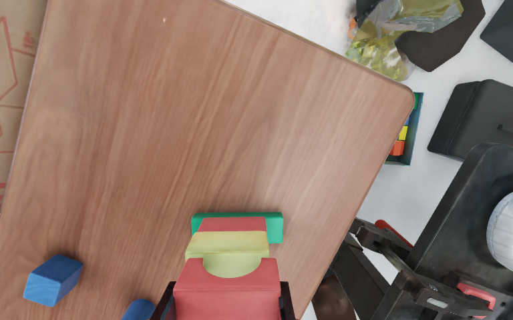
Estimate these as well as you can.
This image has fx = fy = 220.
In the gripper's forward direction, the gap from the tips to the blue block at (53, 289) measures 0.058 m.
The TCP must translate sideways to align with the red-orange rectangular block at (255, 222), by 0.015 m to the right.
The side-to-side move that centers the gripper on the blue block at (53, 289) is 0.174 m to the left.
